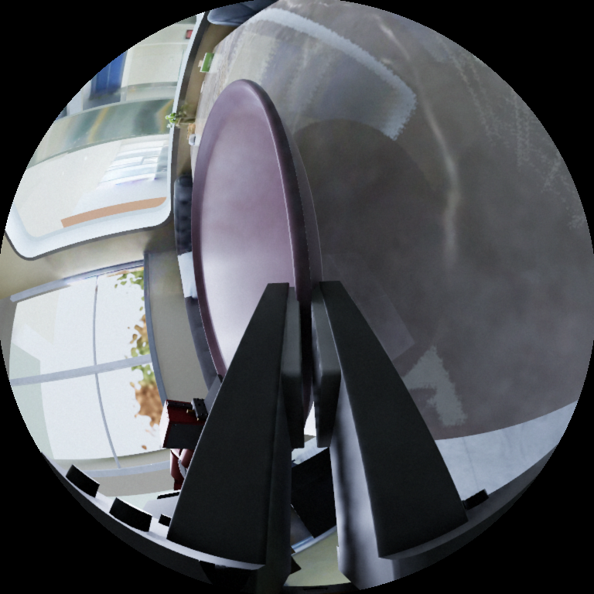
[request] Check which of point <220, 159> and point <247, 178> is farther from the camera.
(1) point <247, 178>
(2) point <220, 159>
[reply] (2) point <220, 159>
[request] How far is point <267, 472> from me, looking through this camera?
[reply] 0.014 m
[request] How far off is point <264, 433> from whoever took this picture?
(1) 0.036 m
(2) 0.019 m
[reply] (2) 0.019 m
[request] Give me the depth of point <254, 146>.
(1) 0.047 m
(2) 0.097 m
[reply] (2) 0.097 m
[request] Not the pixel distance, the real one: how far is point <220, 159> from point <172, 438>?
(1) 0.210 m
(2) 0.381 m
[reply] (2) 0.381 m
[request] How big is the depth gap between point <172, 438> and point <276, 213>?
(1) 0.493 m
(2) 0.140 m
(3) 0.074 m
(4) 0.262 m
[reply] (2) 0.140 m
